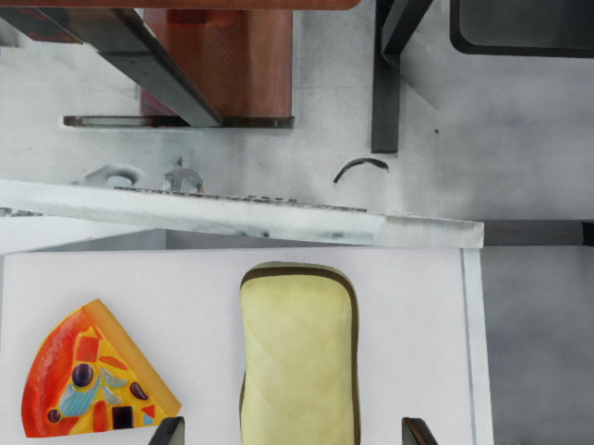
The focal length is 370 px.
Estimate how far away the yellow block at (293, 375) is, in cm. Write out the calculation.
True size ≈ 4.6 cm
Edge pixels: (243, 375), (358, 375)
Size in the image = 358 − 243 = 115 px
Distance = focal length × true size / size in the image = 370 × 4.6 / 115 = 14.8 cm
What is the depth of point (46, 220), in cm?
56.9
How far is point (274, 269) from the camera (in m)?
0.163
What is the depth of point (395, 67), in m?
1.009
